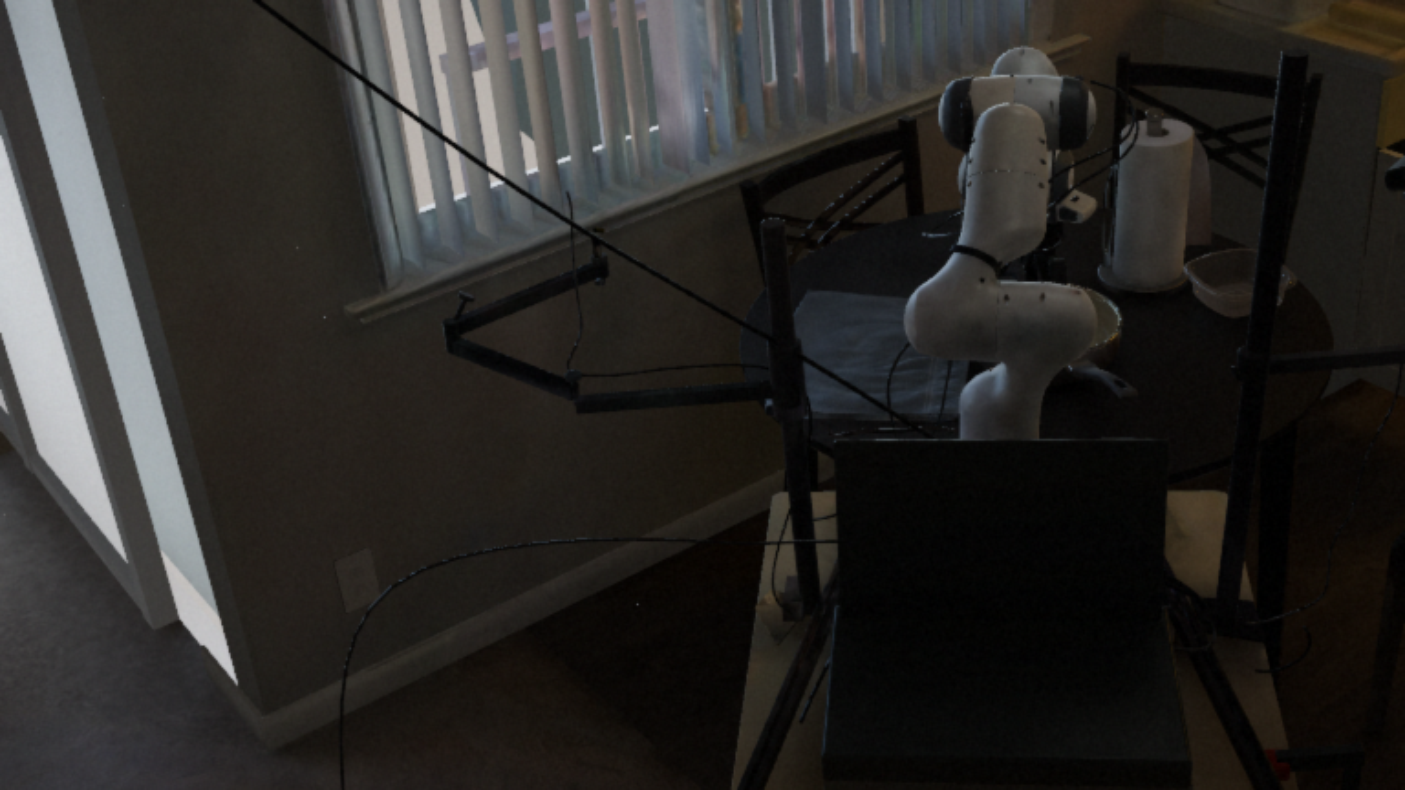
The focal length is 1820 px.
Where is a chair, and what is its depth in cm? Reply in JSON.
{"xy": [769, 189], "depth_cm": 371.0}
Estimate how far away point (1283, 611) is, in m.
3.38
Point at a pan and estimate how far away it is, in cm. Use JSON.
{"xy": [1087, 361], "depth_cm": 308.5}
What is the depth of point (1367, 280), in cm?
414.3
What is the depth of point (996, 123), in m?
2.46
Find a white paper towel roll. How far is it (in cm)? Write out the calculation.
Location: (1177, 160)
Opposite edges: (1160, 283), (1169, 118)
Size in the image = √((1169 - 1160)² + (283 - 118)²) = 165 px
True size ≈ 30.2 cm
Distance from the camera = focal length × true size / size in the image = 1820 × 30.2 / 165 = 333.1 cm
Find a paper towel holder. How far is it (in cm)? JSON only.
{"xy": [1133, 289], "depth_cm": 337.7}
